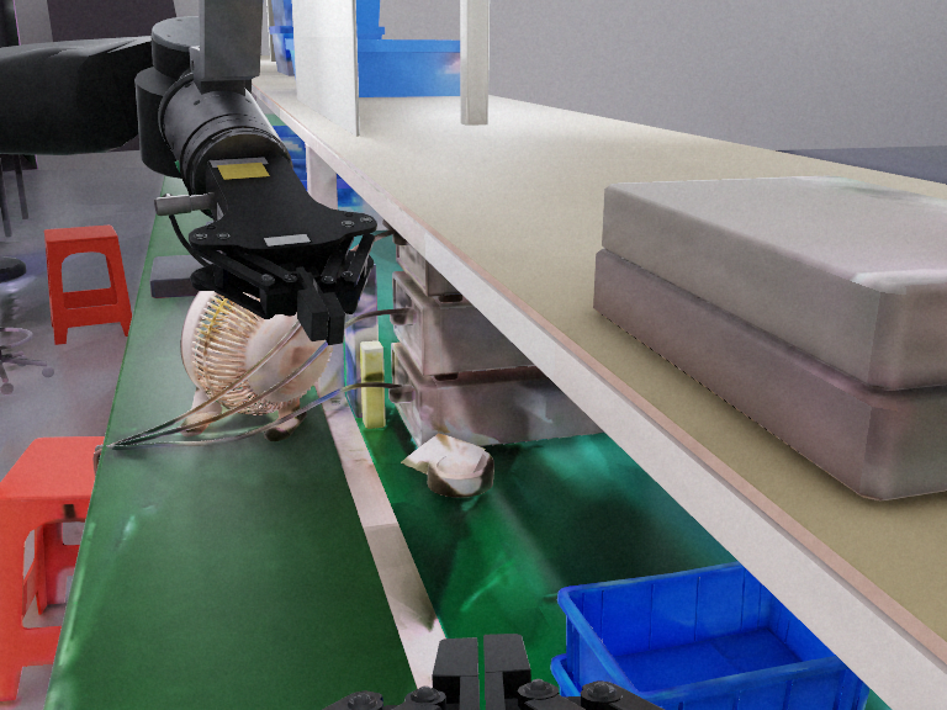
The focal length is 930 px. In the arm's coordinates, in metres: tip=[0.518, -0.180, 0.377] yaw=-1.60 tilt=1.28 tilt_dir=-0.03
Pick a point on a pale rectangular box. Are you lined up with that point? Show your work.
Pale rectangular box: at (911, 425)
Going straight down, the gripper lands: below the picture
Gap right in the picture ≈ 0.113 m
Gap up in the picture ≈ 0.071 m
Picture right, in the arm's axes = (cos(yaw), sin(yaw)) = (cos(-1.60), sin(-1.60)) = (-0.029, -1.000)
Picture up, in the arm's axes = (-sin(yaw), cos(yaw)) = (1.000, -0.029)
Move = gap right * picture right + gap up * picture up = 0.113 * (-0.029, -1.000) + 0.071 * (1.000, -0.029) = (0.068, -0.115) m
New position = tip + move = (0.518, -0.180) + (0.068, -0.115) = (0.586, -0.295) m
Length of the move = sqrt(0.068^2 + (-0.115)^2) = 0.134 m
Lined up (within 0.02 m)? 0.134 >= 0.02, so no
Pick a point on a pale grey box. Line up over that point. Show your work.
Pale grey box: at (772, 263)
Going straight down, the gripper lands: below the picture
Gap right in the picture ≈ 0.090 m
Gap up in the picture ≈ 0.127 m
Picture right, in the arm's axes = (cos(yaw), sin(yaw)) = (cos(-1.60), sin(-1.60)) = (-0.029, -1.000)
Picture up, in the arm's axes = (-sin(yaw), cos(yaw)) = (1.000, -0.029)
Move = gap right * picture right + gap up * picture up = 0.090 * (-0.029, -1.000) + 0.127 * (1.000, -0.029) = (0.124, -0.094) m
New position = tip + move = (0.518, -0.180) + (0.124, -0.094) = (0.642, -0.274) m
Length of the move = sqrt(0.124^2 + (-0.094)^2) = 0.156 m
Lined up to begin with (within 0.02 m)? 0.156 >= 0.02, so no
